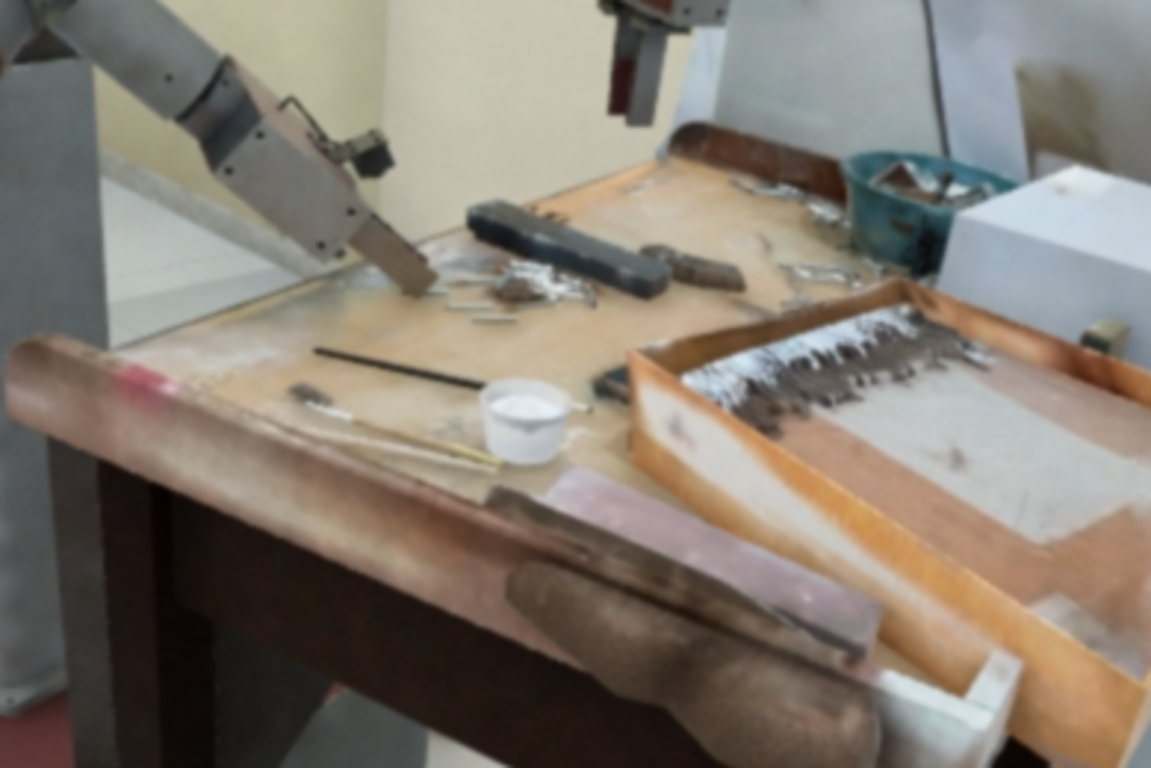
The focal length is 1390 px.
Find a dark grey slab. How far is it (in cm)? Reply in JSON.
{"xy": [621, 267], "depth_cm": 99.7}
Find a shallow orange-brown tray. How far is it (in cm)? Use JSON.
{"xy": [984, 497], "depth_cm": 72.6}
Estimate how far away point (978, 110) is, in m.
1.24
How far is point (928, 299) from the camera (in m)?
0.94
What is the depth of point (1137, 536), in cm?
71.4
